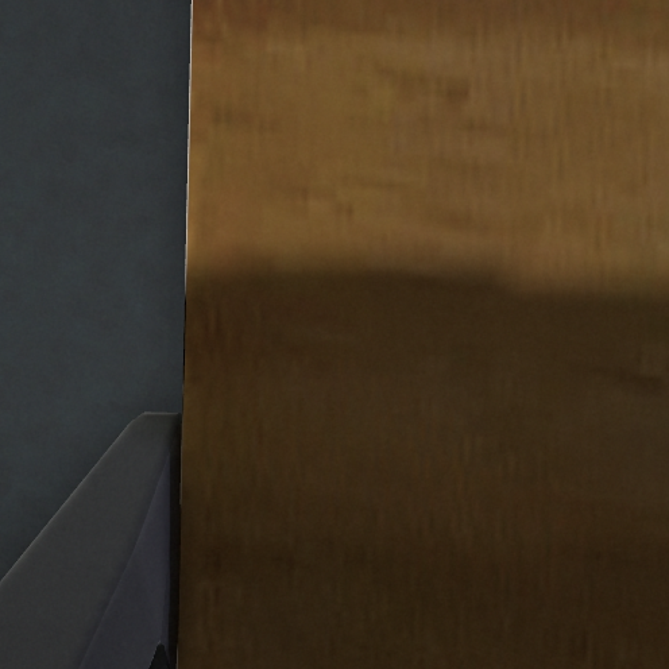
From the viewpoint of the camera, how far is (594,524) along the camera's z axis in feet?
0.275

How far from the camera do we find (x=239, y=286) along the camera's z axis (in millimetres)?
84

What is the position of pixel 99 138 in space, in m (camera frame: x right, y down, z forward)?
(-0.019, -0.016, 0.113)

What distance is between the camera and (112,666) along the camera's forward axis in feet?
0.235

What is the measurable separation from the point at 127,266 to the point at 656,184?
48mm

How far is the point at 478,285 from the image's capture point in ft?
0.274

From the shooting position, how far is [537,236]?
3.27 inches

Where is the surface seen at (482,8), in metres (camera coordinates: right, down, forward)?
(0.009, -0.020, 0.083)

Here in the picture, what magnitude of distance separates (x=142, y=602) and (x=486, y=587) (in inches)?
0.84

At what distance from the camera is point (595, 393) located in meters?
0.083

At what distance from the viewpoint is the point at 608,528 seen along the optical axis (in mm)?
84

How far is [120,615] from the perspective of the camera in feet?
0.239

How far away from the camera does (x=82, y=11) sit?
11.3 centimetres

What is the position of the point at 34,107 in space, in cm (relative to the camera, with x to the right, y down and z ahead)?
(-2.5, -1.9, 11.3)

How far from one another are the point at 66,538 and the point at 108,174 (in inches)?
1.77
